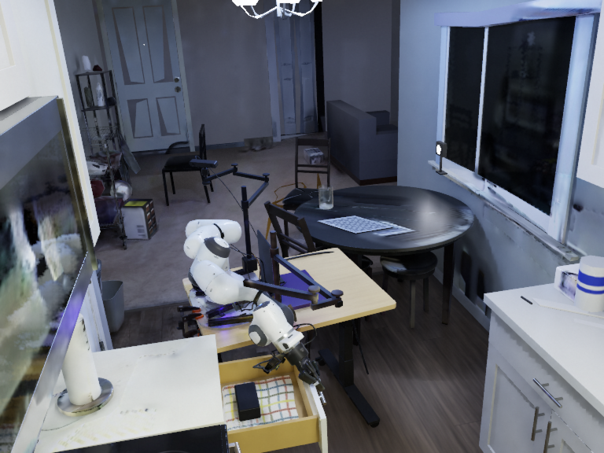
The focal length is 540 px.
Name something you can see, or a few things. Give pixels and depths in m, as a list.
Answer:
- dining table [442, 227]: 3.335 m
- paper towel holder [76, 410]: 1.662 m
- dining chair [289, 216]: 3.282 m
- stool [419, 269]: 3.458 m
- calibration board [353, 223]: 3.445 m
- black rectangular block [244, 404]: 1.857 m

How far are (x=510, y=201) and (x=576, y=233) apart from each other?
0.561 metres

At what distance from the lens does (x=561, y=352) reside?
6.048 feet

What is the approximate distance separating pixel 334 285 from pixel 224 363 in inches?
34.14

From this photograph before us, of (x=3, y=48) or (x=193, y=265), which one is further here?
(x=193, y=265)

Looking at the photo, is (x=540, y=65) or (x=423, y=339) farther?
(x=423, y=339)

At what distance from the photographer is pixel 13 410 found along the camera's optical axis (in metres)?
0.730

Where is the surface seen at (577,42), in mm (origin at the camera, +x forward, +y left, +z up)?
(2425, -1237, 828)

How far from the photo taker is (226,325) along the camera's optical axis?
2.407 m

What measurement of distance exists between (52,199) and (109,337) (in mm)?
2544

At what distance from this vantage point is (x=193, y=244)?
2.161 meters

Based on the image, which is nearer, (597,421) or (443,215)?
(597,421)

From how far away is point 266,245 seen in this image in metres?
2.545

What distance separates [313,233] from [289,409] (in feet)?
5.142

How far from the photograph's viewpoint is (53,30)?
1496 millimetres

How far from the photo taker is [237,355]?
3463 millimetres

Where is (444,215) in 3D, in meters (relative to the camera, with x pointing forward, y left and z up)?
(3.517, -0.929, 0.069)

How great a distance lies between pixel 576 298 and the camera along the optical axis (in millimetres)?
2084
